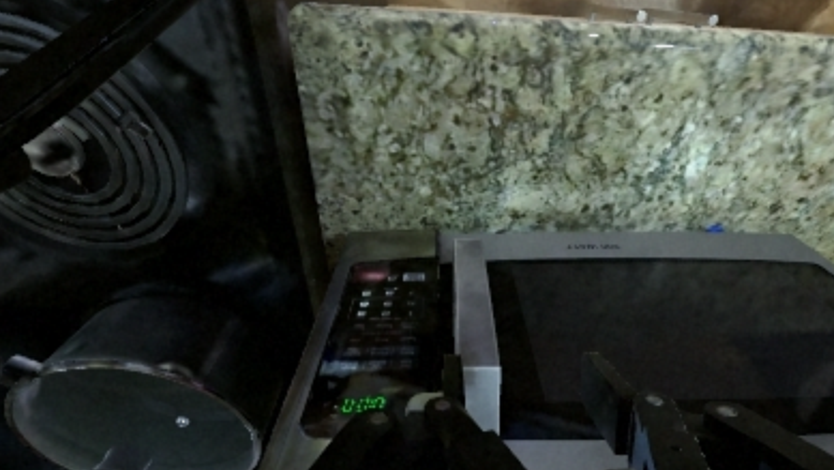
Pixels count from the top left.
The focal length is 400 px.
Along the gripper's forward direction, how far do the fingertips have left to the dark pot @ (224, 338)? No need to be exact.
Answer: 21 cm
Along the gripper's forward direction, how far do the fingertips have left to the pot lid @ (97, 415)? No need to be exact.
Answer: 16 cm
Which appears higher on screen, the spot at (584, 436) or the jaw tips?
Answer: the jaw tips
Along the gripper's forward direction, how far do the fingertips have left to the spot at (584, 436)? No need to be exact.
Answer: 5 cm
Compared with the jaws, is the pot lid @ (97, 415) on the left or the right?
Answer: left
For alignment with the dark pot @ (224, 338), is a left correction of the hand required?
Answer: yep
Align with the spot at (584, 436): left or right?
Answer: right
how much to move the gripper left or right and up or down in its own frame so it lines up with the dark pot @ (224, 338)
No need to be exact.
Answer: left by 24 cm, then down by 6 cm
